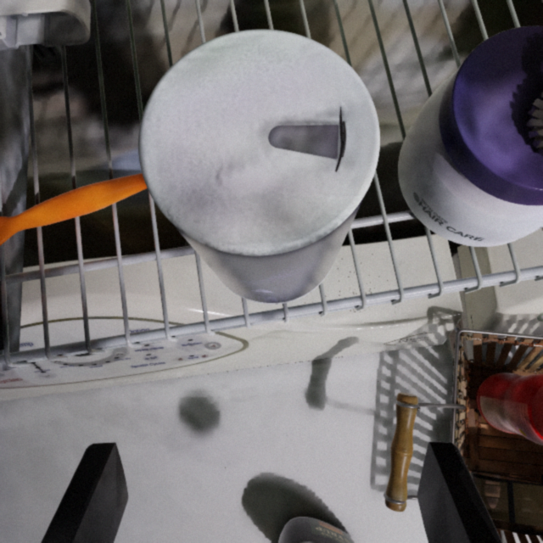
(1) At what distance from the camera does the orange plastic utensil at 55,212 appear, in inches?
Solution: The camera is 11.1in from the orange plastic utensil at 55,212.
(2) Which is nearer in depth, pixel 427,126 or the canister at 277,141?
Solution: That's the canister at 277,141.
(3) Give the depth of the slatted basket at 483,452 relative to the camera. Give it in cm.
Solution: Roughly 53.7cm from the viewpoint.
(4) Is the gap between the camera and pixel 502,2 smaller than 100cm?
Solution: Yes.
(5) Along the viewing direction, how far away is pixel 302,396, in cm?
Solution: Approximately 57.0cm.
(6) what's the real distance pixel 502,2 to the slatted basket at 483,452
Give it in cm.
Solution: Best guess: 52.8cm.
